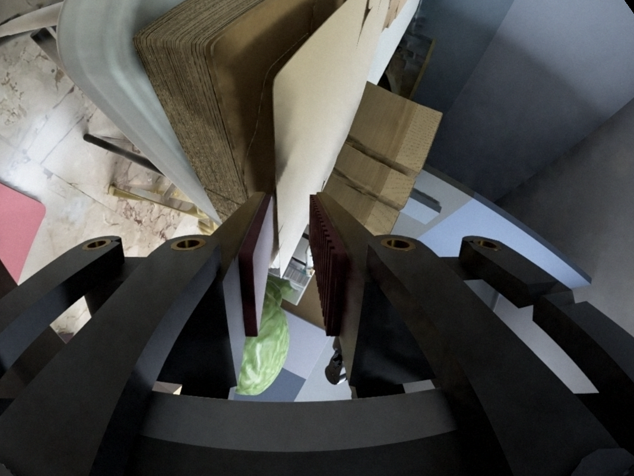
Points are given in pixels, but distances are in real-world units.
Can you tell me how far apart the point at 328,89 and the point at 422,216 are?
6.172 feet

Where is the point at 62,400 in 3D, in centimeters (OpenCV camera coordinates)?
(-1.8, 1.2, 1.2)

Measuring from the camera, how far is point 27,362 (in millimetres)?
227

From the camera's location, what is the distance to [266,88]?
10.5 cm

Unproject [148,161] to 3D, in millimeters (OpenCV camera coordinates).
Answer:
(-412, -193, 602)

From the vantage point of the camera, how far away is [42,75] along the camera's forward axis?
15.68 inches

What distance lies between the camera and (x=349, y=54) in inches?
5.22

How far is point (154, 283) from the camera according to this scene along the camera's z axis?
3.0 centimetres

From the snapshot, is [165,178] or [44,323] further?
[165,178]

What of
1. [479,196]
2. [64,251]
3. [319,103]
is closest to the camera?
[319,103]

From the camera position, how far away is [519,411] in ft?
0.047

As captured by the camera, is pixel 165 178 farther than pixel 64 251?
Yes

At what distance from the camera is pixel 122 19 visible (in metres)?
0.061

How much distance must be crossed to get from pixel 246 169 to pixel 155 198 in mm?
914

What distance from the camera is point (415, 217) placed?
1.934 meters

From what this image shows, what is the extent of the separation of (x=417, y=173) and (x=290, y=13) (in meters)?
0.308

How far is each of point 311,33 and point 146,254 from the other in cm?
146.0
